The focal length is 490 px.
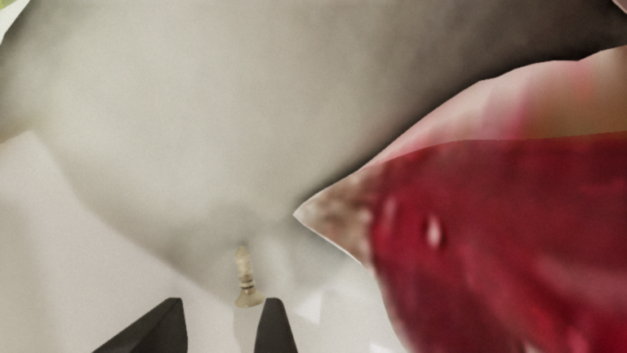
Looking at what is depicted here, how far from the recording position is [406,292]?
0.110 metres

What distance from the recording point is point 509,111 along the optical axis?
0.099m

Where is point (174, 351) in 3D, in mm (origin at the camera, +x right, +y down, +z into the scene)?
(-28, 36, 100)

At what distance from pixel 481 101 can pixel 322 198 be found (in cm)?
4.3

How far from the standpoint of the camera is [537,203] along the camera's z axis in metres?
0.079

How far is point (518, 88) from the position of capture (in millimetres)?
106

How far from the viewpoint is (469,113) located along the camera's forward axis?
0.108 meters

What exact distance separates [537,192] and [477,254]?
18 mm

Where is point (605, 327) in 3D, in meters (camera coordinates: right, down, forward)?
(0.040, 0.021, 0.067)

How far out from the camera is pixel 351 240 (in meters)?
0.120

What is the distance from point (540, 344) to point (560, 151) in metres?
0.031

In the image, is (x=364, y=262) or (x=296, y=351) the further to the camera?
(x=364, y=262)

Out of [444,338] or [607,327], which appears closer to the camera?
[607,327]

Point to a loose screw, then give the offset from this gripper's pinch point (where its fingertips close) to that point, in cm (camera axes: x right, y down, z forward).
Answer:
(243, 265), offset (0.2, -0.9, 1.5)

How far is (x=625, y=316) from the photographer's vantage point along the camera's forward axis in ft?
0.214

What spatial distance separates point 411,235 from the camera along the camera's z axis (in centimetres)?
10.8
